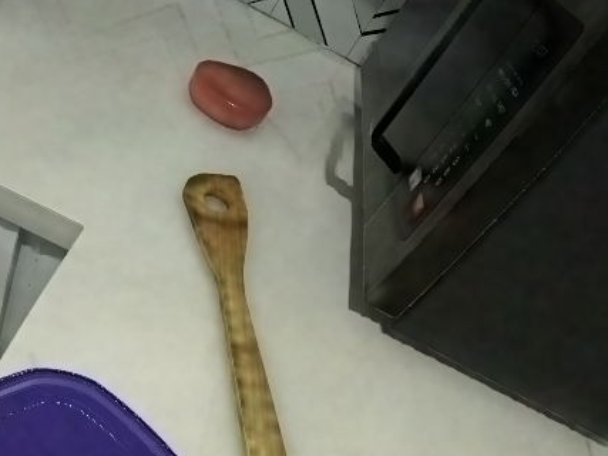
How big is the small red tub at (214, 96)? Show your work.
True size ~ 9.1 cm
Edge pixels: (191, 75), (267, 113)
Size in pixels = sqrt((267 - 191)**2 + (113 - 75)**2) = 85 px
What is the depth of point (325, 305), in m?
0.458
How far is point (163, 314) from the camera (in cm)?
37.7
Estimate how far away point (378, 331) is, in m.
0.468
